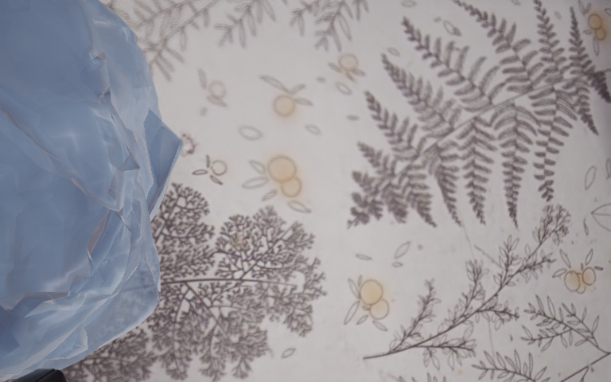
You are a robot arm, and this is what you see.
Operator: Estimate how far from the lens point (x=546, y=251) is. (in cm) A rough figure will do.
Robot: 31 centimetres from the camera.
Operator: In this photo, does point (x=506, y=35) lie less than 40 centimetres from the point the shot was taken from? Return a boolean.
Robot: true
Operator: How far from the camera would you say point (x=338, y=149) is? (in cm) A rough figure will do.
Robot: I'd estimate 27 centimetres.
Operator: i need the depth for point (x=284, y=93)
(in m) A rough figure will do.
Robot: Close to 0.26 metres.
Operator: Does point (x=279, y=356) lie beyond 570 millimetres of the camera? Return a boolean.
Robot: false
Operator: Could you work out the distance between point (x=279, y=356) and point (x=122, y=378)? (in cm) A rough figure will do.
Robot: Estimated: 6 centimetres.
